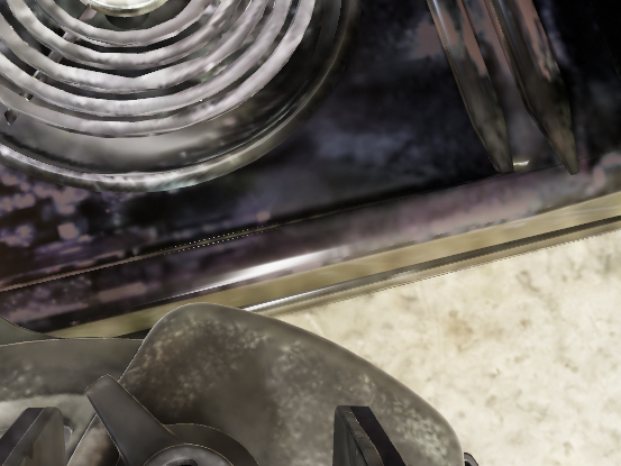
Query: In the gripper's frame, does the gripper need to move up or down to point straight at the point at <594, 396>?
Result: down
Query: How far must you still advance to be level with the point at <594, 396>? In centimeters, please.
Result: ~26.7 cm
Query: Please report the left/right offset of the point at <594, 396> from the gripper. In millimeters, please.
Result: 194 mm to the right
